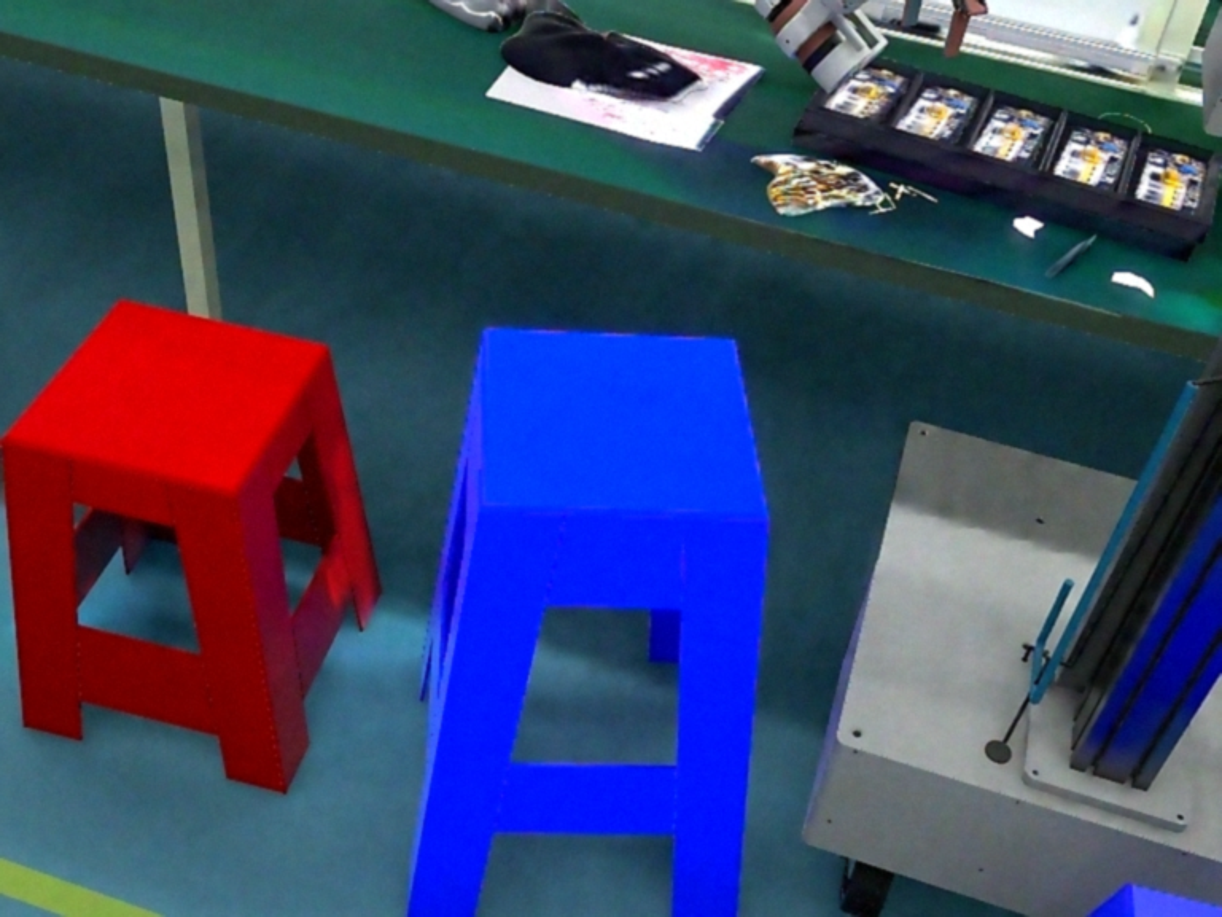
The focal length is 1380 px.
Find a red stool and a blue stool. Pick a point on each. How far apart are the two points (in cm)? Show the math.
Red stool: pixel (194, 478), depth ≈ 151.5 cm
Blue stool: pixel (643, 492), depth ≈ 134.3 cm
Gap across the image ≈ 48.8 cm
Depth gap = 151.5 − 134.3 = 17.2 cm
Total distance = √(gap across the image² + depth gap²) = √(48.8² + 17.2²) = 51.7 cm
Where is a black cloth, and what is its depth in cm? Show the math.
Location: (570, 66)
Edge pixels: (512, 35), (690, 93)
Size in pixels = √((690 − 512)² + (93 − 35)²) = 187 px
Actual size ≈ 25.2 cm
Distance = focal length × actual size ÷ size in pixels = 1380 × 25.2 ÷ 187 = 186.0 cm
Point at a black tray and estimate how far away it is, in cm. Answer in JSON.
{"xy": [1144, 214], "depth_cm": 160.2}
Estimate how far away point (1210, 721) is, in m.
1.524
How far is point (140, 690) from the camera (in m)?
1.739
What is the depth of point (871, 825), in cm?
152.4
